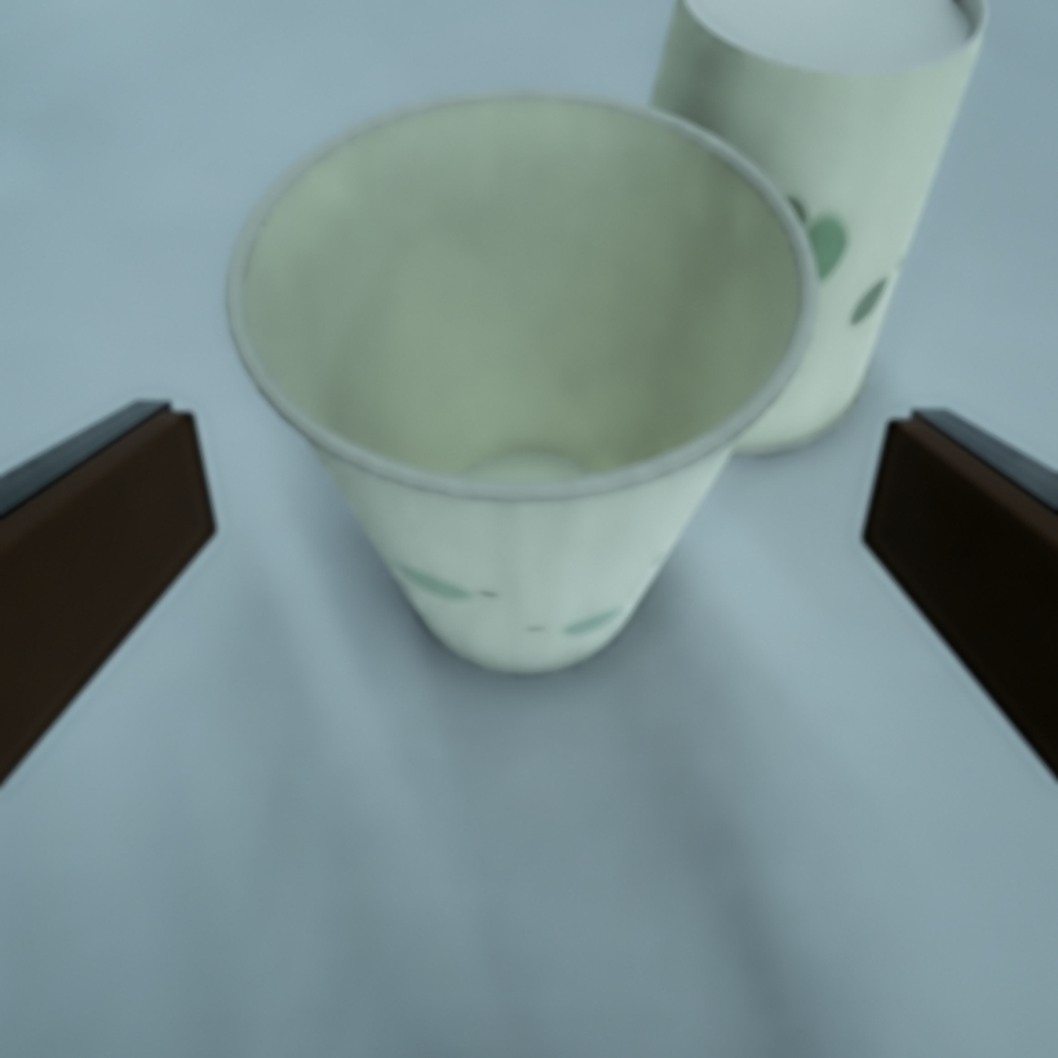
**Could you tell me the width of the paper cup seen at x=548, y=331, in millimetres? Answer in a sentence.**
The width of the paper cup seen at x=548, y=331 is 72 millimetres.

